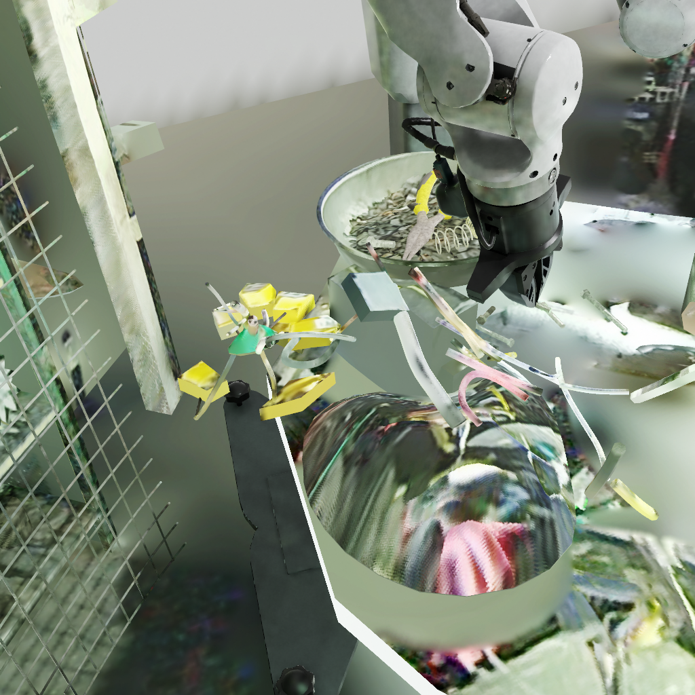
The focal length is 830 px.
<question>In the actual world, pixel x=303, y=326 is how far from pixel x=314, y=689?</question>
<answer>Approx. 0.930 metres.</answer>
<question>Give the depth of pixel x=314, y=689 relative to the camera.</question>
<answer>Approx. 1.406 metres.</answer>
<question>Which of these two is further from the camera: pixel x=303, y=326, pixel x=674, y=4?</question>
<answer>Pixel x=674, y=4.</answer>
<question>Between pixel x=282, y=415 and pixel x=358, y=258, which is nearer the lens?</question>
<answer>Pixel x=282, y=415.</answer>
